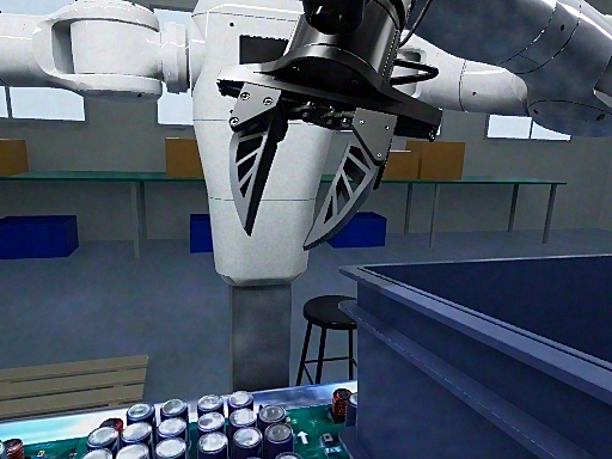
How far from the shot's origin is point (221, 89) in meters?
0.286

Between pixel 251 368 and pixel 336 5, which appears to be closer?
pixel 336 5

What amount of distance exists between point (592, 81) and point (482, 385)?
1.250ft

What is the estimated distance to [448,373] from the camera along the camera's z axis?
195 millimetres

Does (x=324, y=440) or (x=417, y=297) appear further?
(x=324, y=440)

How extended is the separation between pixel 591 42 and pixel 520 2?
0.110m

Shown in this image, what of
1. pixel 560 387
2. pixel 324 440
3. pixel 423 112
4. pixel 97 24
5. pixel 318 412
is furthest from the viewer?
pixel 318 412

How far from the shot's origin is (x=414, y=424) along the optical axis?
0.793ft

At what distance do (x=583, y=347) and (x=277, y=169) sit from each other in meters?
0.422

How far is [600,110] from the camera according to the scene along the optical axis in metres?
0.435

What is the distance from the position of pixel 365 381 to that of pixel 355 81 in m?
0.214

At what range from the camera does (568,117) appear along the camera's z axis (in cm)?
45.9

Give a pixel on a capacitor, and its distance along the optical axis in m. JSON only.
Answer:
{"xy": [209, 422], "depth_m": 0.519}

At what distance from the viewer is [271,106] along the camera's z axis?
25.5cm

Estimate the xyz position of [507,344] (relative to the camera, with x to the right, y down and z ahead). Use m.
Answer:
(0.073, 0.042, 0.150)

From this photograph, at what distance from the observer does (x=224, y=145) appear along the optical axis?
58.0cm

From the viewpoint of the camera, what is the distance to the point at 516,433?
0.479 ft

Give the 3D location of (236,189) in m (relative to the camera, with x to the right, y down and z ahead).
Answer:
(-0.042, -0.024, 0.250)
